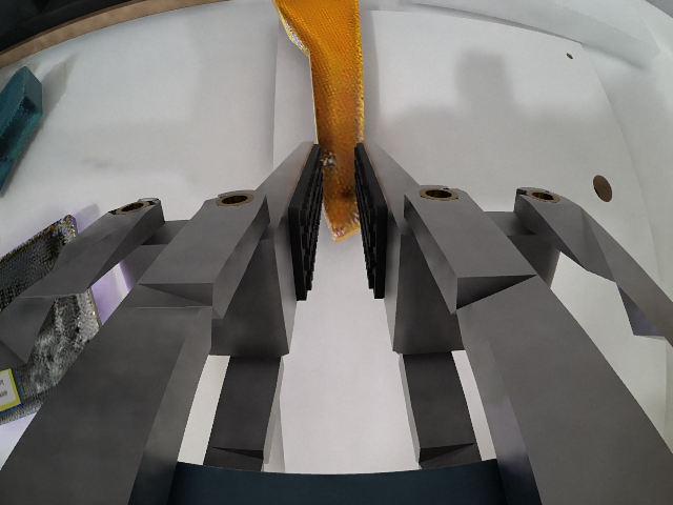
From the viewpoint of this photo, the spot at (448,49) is 0.180 metres away.
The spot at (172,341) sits 0.022 metres from the camera.
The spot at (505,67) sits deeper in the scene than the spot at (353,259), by 0.036 metres.
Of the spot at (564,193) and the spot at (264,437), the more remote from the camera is the spot at (564,193).
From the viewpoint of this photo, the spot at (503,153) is 0.165 metres away.
